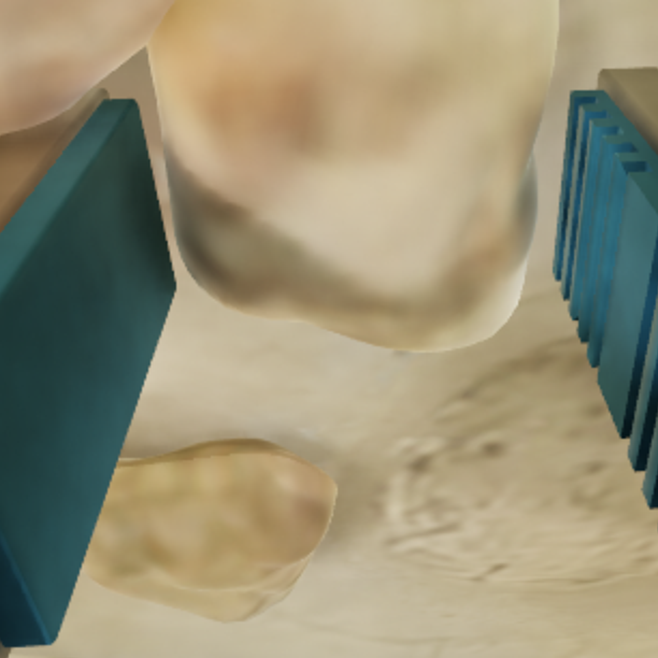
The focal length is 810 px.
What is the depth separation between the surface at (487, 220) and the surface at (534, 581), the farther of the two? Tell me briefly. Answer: It's 13.0 cm deeper.
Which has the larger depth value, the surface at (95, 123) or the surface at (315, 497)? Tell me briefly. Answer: The surface at (315, 497) lies farther out.
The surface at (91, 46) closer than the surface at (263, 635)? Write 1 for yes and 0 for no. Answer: 1
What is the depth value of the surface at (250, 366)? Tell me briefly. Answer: Roughly 12.4 cm.
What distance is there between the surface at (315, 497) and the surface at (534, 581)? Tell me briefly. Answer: It comes to 9.6 cm.
